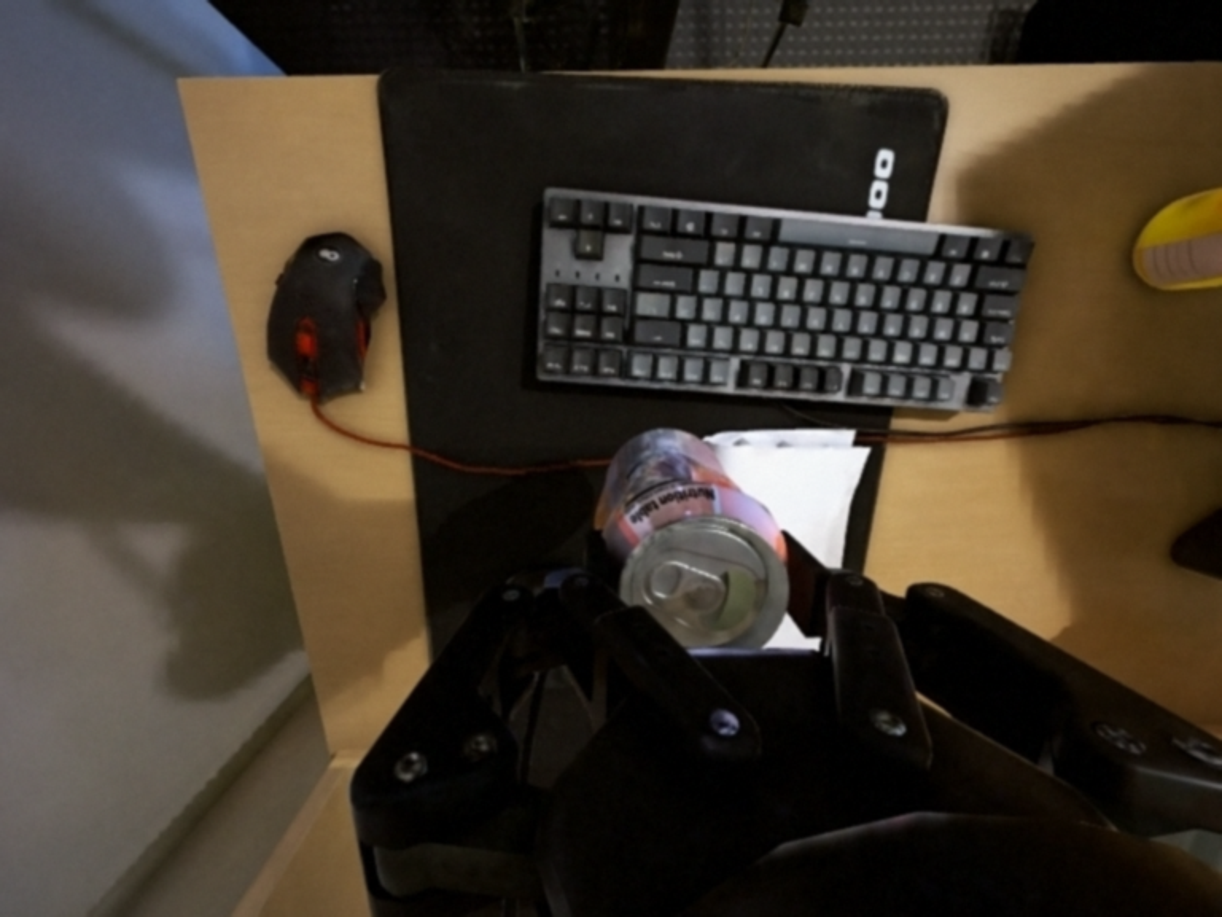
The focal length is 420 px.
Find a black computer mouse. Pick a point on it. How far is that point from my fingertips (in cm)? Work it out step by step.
Where the fingertips would meet: at (684, 546), depth ≈ 16.9 cm
Black computer mouse: at (323, 343), depth ≈ 30.4 cm
Ahead = object depth − fingertip depth = 30.4 − 16.9 = 13.5 cm
Right of the fingertips ≈ -23.6 cm
Down from the fingertips ≈ -11.8 cm
Distance = √(ahead² + right² + down²) = √(13.5² + (-23.6)² + (-11.8)²) = 29.6 cm
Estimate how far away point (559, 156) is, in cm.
30.6
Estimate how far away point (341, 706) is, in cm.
41.7
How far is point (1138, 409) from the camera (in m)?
0.362
